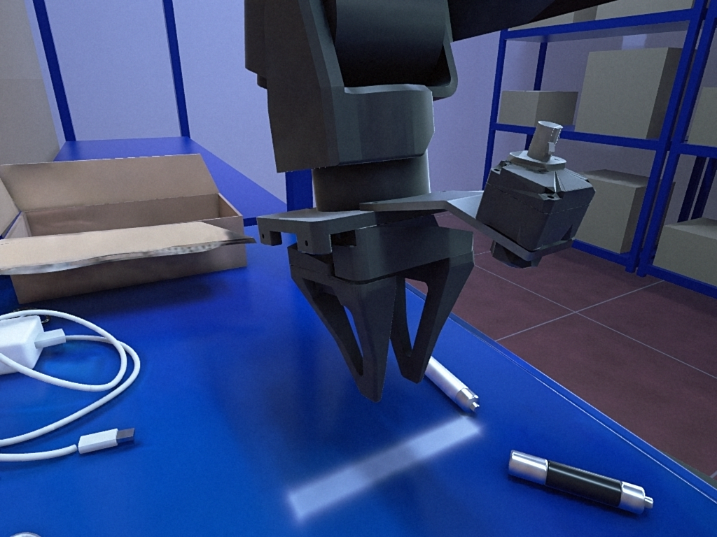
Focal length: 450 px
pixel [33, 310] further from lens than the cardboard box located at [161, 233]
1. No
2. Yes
1.
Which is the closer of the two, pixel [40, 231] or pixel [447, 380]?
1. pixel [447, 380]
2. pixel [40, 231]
1.
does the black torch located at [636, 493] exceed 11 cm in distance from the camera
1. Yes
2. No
1.
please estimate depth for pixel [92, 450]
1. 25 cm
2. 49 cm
1.
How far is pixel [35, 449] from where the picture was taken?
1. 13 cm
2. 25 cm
2.
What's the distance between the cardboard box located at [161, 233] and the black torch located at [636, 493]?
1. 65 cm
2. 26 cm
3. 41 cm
3.
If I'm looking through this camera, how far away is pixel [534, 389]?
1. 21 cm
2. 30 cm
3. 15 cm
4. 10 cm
2.
